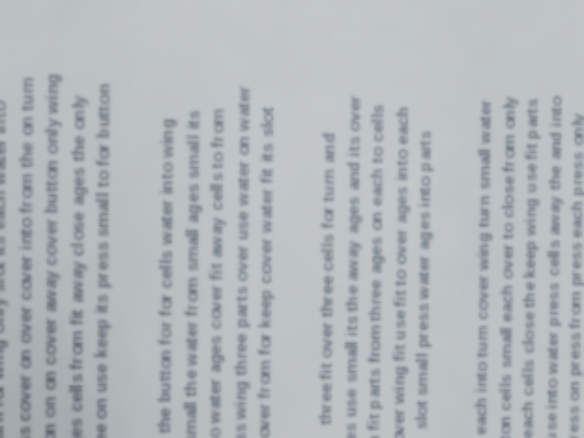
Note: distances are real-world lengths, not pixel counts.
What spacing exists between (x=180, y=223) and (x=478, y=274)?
41 mm

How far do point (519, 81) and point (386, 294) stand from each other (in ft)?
0.11

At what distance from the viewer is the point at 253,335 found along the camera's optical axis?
183 mm

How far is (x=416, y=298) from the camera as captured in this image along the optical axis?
0.18 metres

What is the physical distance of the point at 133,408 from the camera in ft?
0.59

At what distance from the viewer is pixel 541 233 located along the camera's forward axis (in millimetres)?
188

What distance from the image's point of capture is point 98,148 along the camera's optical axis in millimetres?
181

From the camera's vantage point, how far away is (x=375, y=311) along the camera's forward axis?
0.18 m

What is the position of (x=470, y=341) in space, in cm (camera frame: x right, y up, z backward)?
(2.4, -1.7, -18.6)

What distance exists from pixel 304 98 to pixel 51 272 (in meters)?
0.04

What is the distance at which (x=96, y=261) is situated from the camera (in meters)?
0.18

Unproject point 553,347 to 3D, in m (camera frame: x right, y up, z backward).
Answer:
(0.036, -0.018, -0.187)

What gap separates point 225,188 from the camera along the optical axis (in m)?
0.18
